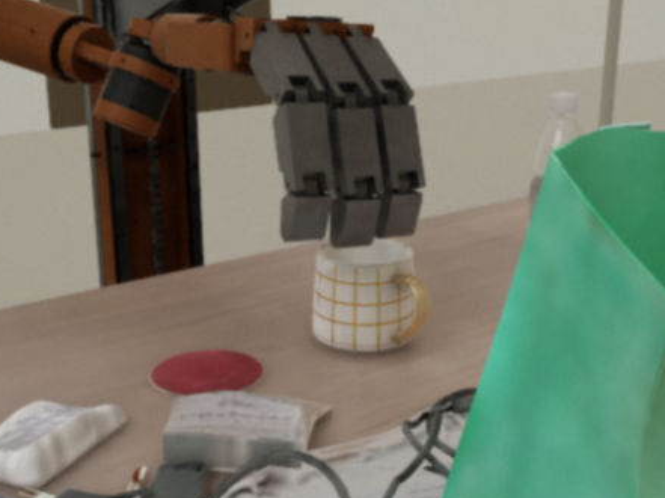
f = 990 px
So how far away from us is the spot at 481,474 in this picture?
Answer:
37.8cm
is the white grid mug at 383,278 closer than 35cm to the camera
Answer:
nope
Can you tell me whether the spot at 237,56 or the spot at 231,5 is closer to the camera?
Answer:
the spot at 237,56
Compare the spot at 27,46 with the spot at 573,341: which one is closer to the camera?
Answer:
the spot at 573,341
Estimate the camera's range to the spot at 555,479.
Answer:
32.6cm
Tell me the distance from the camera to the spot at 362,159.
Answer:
70.7cm
